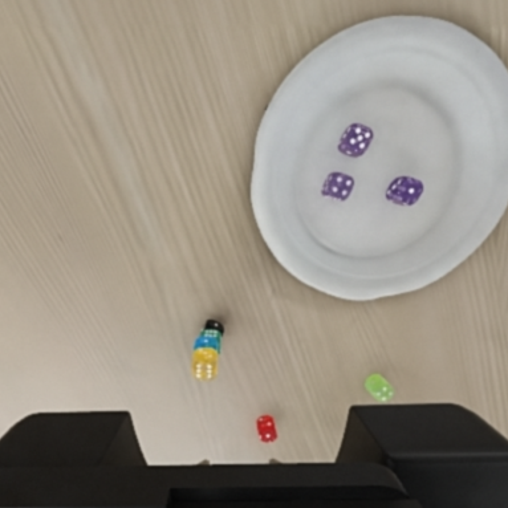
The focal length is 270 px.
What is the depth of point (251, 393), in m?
0.22
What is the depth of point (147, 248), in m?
0.19
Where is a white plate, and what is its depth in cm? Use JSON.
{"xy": [435, 76], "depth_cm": 15.2}
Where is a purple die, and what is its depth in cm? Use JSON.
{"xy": [338, 191], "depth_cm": 16.1}
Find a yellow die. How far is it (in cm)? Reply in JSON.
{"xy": [200, 360], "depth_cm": 14.6}
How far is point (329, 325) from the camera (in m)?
0.20
